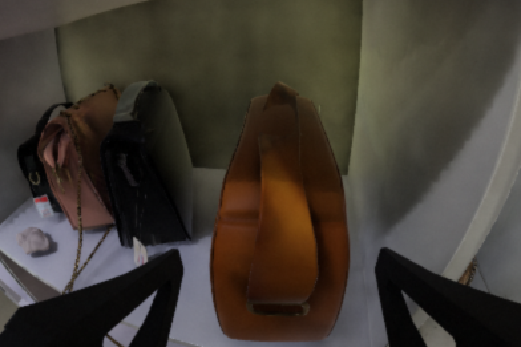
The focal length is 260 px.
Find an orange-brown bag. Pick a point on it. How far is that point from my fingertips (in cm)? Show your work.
Where the fingertips would meet: pixel (278, 264), depth ≈ 10.4 cm
Orange-brown bag: pixel (286, 241), depth ≈ 11.4 cm
Ahead = object depth − fingertip depth = 11.4 − 10.4 = 1.0 cm
Right of the fingertips ≈ 0.4 cm
Down from the fingertips ≈ -0.7 cm
Straight-line distance = √(ahead² + right² + down²) = √(1.0² + 0.4² + (-0.7)²) = 1.3 cm
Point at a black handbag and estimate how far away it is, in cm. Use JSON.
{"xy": [164, 168], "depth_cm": 26.9}
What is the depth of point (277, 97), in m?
0.258
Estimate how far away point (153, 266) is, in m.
0.080
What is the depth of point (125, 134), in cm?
22.5
